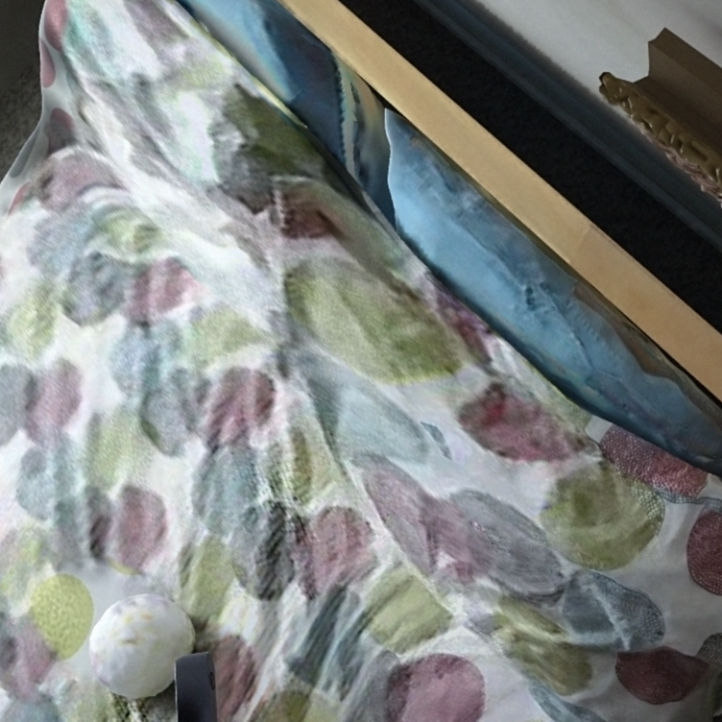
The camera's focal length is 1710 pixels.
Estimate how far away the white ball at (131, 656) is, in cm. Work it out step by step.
Physical size ~ 15.0 cm
Edge pixels: (109, 690), (169, 600)
Size in the image = sqrt((169 - 109)**2 + (690 - 600)**2) = 108 px
Distance from the camera = focal length * physical size / size in the image = 1710 * 15.0 / 108 = 237.5 cm
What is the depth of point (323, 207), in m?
2.263
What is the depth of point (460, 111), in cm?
205.0
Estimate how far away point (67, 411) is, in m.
2.710
